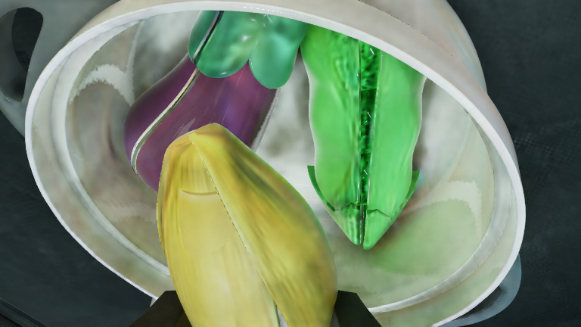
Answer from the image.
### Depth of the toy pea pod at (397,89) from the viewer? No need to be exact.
5 inches

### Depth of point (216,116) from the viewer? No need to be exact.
5 inches

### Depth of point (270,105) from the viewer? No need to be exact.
5 inches

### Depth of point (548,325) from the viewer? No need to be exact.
9 inches

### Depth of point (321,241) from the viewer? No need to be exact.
4 inches

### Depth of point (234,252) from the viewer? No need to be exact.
3 inches

